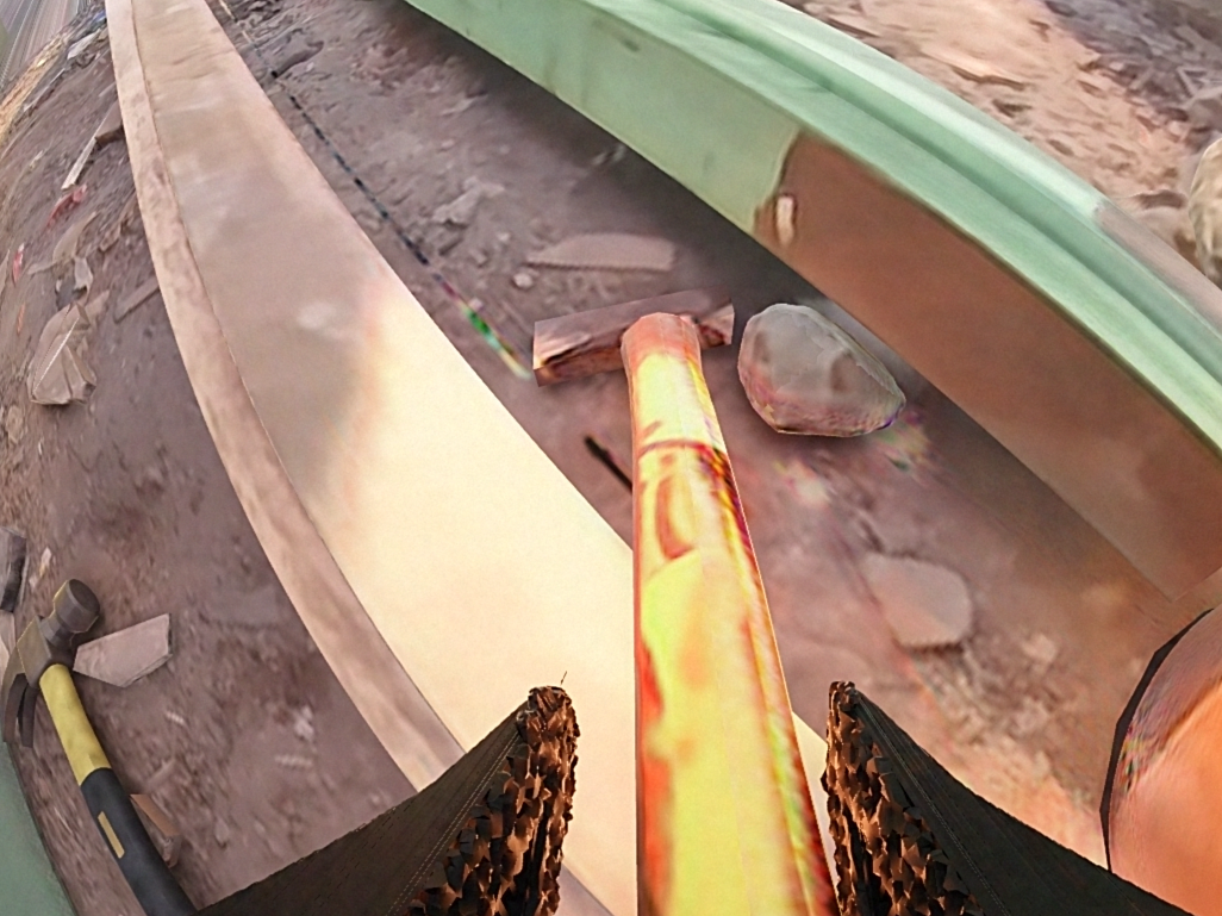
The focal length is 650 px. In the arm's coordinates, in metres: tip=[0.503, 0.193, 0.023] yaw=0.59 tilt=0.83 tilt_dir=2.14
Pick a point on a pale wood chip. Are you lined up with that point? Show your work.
Pale wood chip: pixel (135, 653)
Where the gripper would land if lowered straight down: (698, 718)
Error right in the picture ≈ -0.285 m
Error up in the picture ≈ -0.008 m, after correcting for the viewing angle (in raw pixels, the point is above the landing spot)
Picture right, in the arm's axes = (cos(yaw), sin(yaw)) = (cos(0.59), sin(0.59)) = (0.831, 0.556)
Picture up, in the arm's axes = (-sin(yaw), cos(yaw)) = (-0.556, 0.831)
Move = error right × picture right + error up × picture up = -0.285 × (0.831, 0.556) + (-0.008) × (-0.556, 0.831) = (-0.232, -0.165) m
Target = tip + move = (0.503, 0.193) + (-0.232, -0.165) = (0.271, 0.028) m
Length of the move = √((-0.232)² + (-0.165)²) = 0.285 m
Lined up (within 0.02 m)? 0.285 ≥ 0.02, so no
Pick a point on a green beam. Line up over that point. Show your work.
Green beam: pixel (1098, 406)
Where the gripper would land if lowered straight down: (698, 718)
Error right in the picture ≈ 0.112 m
Error up in the picture ≈ 0.072 m
Picture right, in the arm's axes = (cos(yaw), sin(yaw)) = (cos(0.59), sin(0.59)) = (0.831, 0.556)
Picture up, in the arm's axes = (-sin(yaw), cos(yaw)) = (-0.556, 0.831)
Move = error right × picture right + error up × picture up = 0.112 × (0.831, 0.556) + 0.072 × (-0.556, 0.831) = (0.053, 0.122) m
Target = tip + move = (0.503, 0.193) + (0.053, 0.122) = (0.556, 0.315) m
Length of the move = √(0.053² + 0.122²) = 0.133 m
Lined up to begin with (within 0.02 m)? 0.133 ≥ 0.02, so no
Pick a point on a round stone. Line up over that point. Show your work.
Round stone: pixel (800, 397)
Where the gripper would land if lowered straight down: (698, 718)
Error right in the picture ≈ 0.036 m
Error up in the picture ≈ 0.102 m
Picture right, in the arm's axes = (cos(yaw), sin(yaw)) = (cos(0.59), sin(0.59)) = (0.831, 0.556)
Picture up, in the arm's axes = (-sin(yaw), cos(yaw)) = (-0.556, 0.831)
Move = error right × picture right + error up × picture up = 0.036 × (0.831, 0.556) + 0.102 × (-0.556, 0.831) = (-0.027, 0.105) m
Target = tip + move = (0.503, 0.193) + (-0.027, 0.105) = (0.476, 0.298) m
Length of the move = √((-0.027)² + 0.105²) = 0.108 m
Lined up to begin with (within 0.02 m)? 0.108 ≥ 0.02, so no
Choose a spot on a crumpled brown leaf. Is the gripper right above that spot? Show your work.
Crumpled brown leaf: pixel (69, 382)
Where the gripper would land if lowered straight down: (698, 718)
Error right in the picture ≈ -0.386 m
Error up in the picture ≈ 0.135 m
Picture right, in the arm's axes = (cos(yaw), sin(yaw)) = (cos(0.59), sin(0.59)) = (0.831, 0.556)
Picture up, in the arm's axes = (-sin(yaw), cos(yaw)) = (-0.556, 0.831)
Move = error right × picture right + error up × picture up = -0.386 × (0.831, 0.556) + 0.135 × (-0.556, 0.831) = (-0.396, -0.102) m
Target = tip + move = (0.503, 0.193) + (-0.396, -0.102) = (0.107, 0.091) m
Length of the move = √((-0.396)² + (-0.102)²) = 0.409 m
Lined up (within 0.02 m)? 0.409 ≥ 0.02, so no
